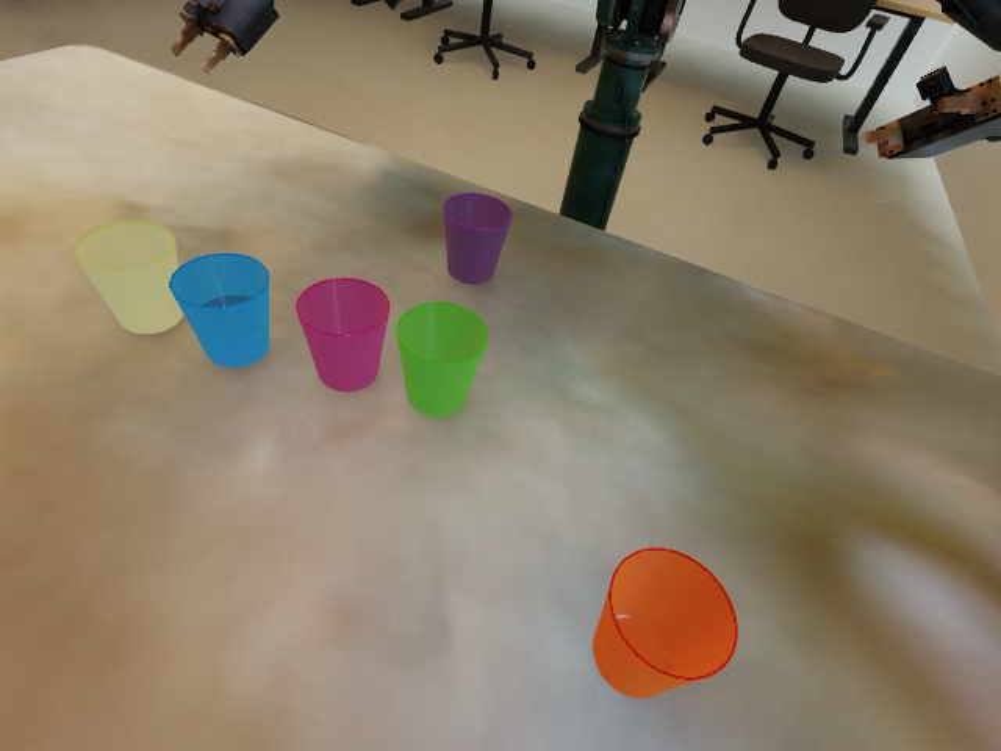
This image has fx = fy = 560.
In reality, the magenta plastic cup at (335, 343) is 74 mm wide.
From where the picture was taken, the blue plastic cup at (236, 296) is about 537 mm away.
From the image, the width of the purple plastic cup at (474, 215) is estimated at 66 mm.
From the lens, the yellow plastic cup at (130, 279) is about 484 mm away.
